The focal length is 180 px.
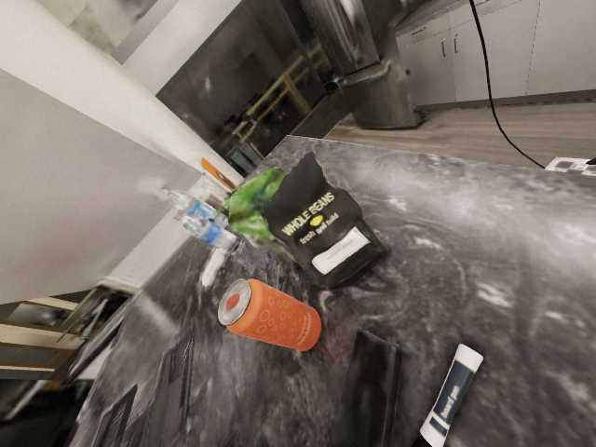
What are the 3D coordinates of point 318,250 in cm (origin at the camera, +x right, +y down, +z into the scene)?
(3.0, 4.0, 27.0)

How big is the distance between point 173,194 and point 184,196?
0.036m

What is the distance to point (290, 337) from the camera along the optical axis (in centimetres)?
24.1

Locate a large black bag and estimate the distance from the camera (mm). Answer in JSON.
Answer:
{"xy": [353, 249], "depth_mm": 270}

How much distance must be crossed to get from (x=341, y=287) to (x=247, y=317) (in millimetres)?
168

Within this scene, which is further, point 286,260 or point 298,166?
point 286,260

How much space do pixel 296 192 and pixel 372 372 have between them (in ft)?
0.767

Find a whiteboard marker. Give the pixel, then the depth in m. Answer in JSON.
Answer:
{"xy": [432, 431], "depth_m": 0.164}

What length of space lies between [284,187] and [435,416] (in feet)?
0.940

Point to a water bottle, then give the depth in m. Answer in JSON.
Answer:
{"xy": [200, 229], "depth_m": 0.543}

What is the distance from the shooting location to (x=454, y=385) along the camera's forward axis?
172 mm

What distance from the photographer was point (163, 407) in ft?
1.342

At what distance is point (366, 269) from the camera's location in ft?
0.972

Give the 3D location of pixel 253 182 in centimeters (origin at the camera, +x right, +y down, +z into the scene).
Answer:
(-7.1, -6.5, 28.9)

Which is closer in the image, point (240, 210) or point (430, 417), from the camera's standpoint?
point (430, 417)

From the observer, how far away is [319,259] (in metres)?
0.276

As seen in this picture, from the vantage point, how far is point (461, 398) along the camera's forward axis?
168mm

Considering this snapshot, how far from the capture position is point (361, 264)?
28.7 cm

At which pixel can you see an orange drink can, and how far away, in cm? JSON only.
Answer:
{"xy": [240, 311], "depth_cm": 20.4}

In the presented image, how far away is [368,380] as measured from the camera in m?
0.201

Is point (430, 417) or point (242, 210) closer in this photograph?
point (430, 417)
